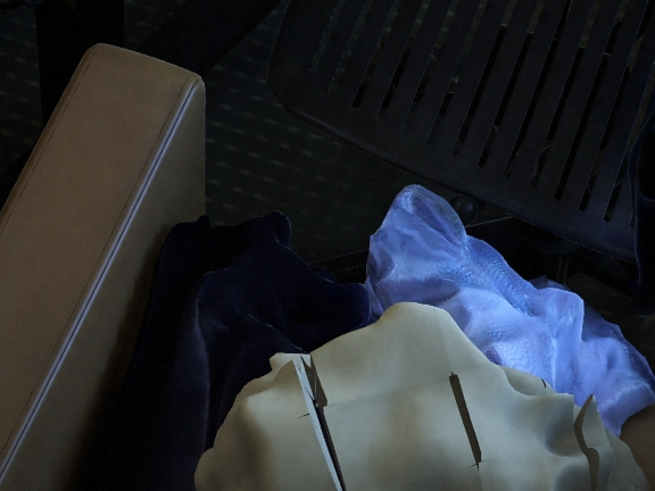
<question>I want to know how far the black office chair seen at (548, 213) is from the camera.</question>
<answer>about 2.40 m</answer>
<question>The spot at (123, 193) — depth?</question>
<answer>about 2.14 m</answer>
<question>What's the depth to the spot at (311, 106)?</question>
<answer>about 2.45 m</answer>
<question>Find the distance between the spot at (334, 131) and the camera.</question>
<answer>about 2.43 m</answer>
<question>Depth to the spot at (180, 367), please.</question>
<answer>about 2.18 m</answer>
<question>Estimate the camera's range to the spot at (159, 359).</question>
<answer>about 2.19 m</answer>
<question>Now find how far the black office chair seen at (548, 213) is from the spot at (123, 193).</question>
<answer>about 0.45 m</answer>
